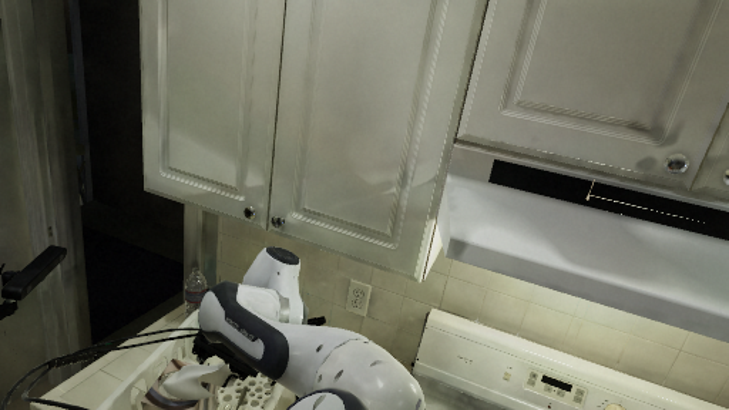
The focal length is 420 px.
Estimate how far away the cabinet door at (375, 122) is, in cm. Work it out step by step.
Actual span ~ 37.2 cm
Edge pixels: (279, 100), (454, 141)
Span in pixels = sqrt((454 - 279)**2 + (141 - 100)**2) = 180 px
Depth = focal length * actual span / span in pixels = 420 * 37.2 / 180 = 86.8 cm
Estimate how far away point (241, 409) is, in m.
1.043
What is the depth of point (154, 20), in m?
0.947
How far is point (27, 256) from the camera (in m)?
1.880
